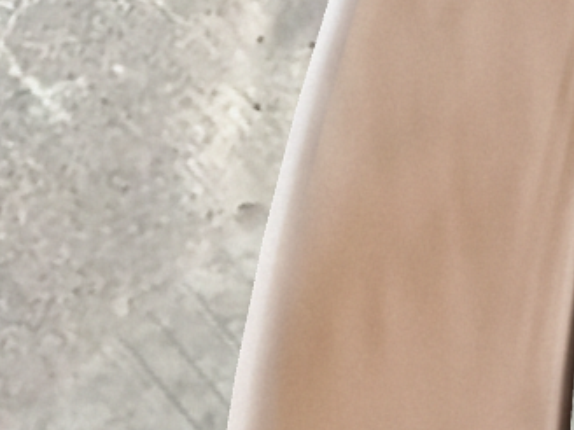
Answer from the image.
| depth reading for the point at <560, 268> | 3.6 in. |
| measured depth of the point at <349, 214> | 3.7 in. |
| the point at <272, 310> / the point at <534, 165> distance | 1.2 in. |
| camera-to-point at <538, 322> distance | 3.6 in. |
